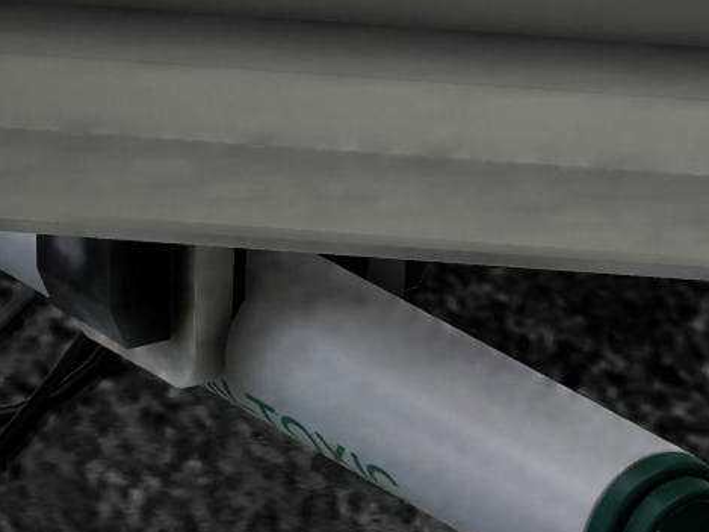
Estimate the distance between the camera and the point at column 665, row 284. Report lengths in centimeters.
That's 168.0 cm.
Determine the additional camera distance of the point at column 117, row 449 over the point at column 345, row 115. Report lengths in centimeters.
By about 123.3 cm.
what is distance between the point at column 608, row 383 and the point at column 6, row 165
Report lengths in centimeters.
Looks like 124.1 cm.
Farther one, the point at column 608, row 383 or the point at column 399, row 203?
The point at column 608, row 383.
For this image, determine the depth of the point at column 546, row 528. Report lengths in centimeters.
It's roughly 50.5 cm from the lens.
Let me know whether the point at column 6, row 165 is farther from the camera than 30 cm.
yes
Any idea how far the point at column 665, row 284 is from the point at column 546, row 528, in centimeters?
About 117.7 cm apart.
